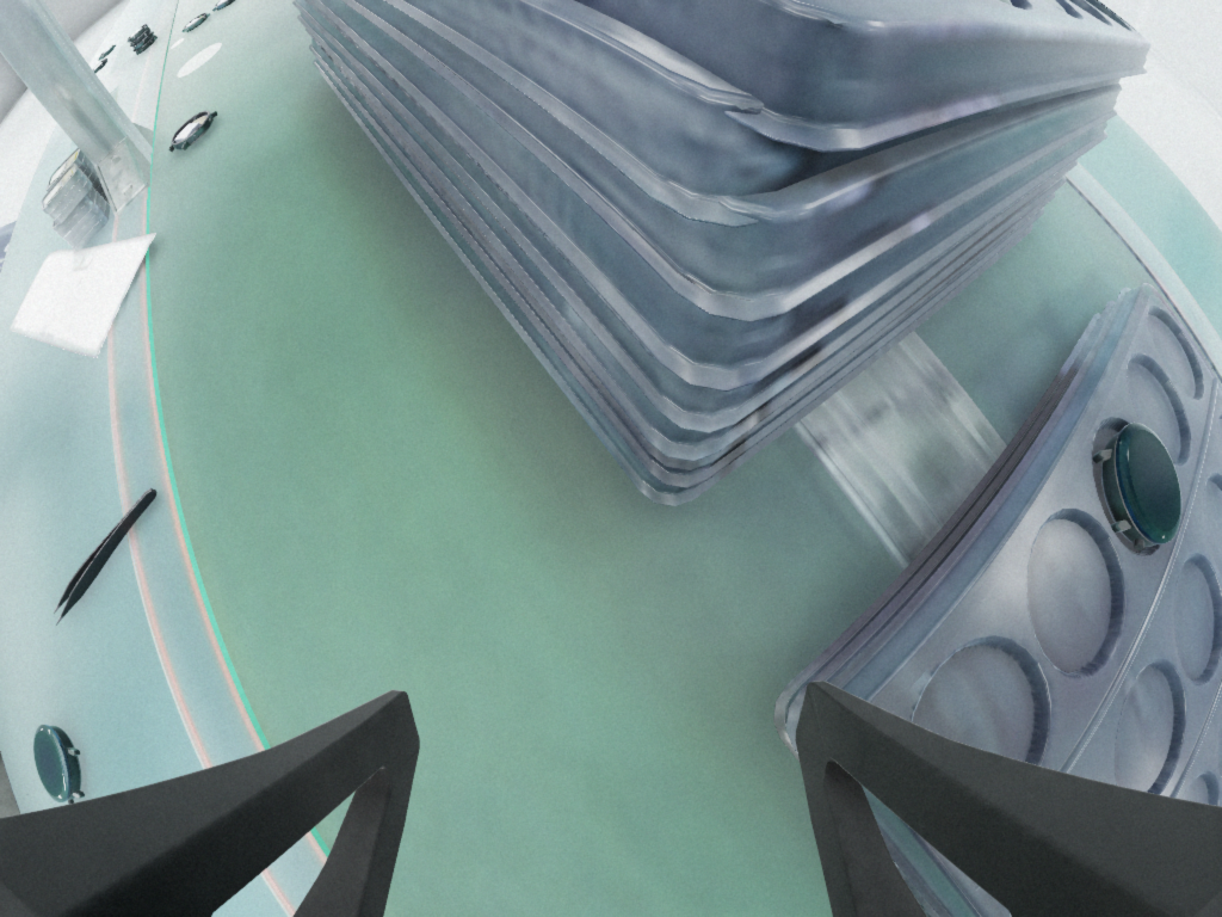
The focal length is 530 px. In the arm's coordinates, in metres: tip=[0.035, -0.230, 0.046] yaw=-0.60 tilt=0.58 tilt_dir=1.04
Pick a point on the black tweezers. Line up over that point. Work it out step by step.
Black tweezers: pixel (112, 536)
Going straight down, the gripper lands at: (619, 680)
Error right in the image: about -0.247 m
Error up in the image: about 0.037 m
Image right, in the arm's axes = (cos(yaw), sin(yaw)) = (cos(-0.60), sin(-0.60)) = (0.825, -0.565)
Image up, in the arm's axes = (-sin(yaw), cos(yaw)) = (0.565, 0.825)
Move = error right * image right + error up * image up = -0.247 * (0.825, -0.565) + 0.037 * (0.565, 0.825) = (-0.183, 0.170) m
New position = tip + move = (0.035, -0.230) + (-0.183, 0.170) = (-0.148, -0.060) m
Length of the move = sqrt((-0.183)^2 + 0.170^2) = 0.250 m
Lined up already (within 0.02 m)? 0.250 >= 0.02, so no
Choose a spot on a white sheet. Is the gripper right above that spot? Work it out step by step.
White sheet: pixel (97, 287)
Going straight down, the gripper lands at: (619, 680)
Error right in the image: about -0.375 m
Error up in the image: about 0.211 m
Image right, in the arm's axes = (cos(yaw), sin(yaw)) = (cos(-0.60), sin(-0.60)) = (0.825, -0.565)
Image up, in the arm's axes = (-sin(yaw), cos(yaw)) = (0.565, 0.825)
Move = error right * image right + error up * image up = -0.375 * (0.825, -0.565) + 0.211 * (0.565, 0.825) = (-0.190, 0.386) m
New position = tip + move = (0.035, -0.230) + (-0.190, 0.386) = (-0.155, 0.156) m
Length of the move = sqrt((-0.190)^2 + 0.386^2) = 0.430 m
Lined up (within 0.02 m)? 0.430 >= 0.02, so no
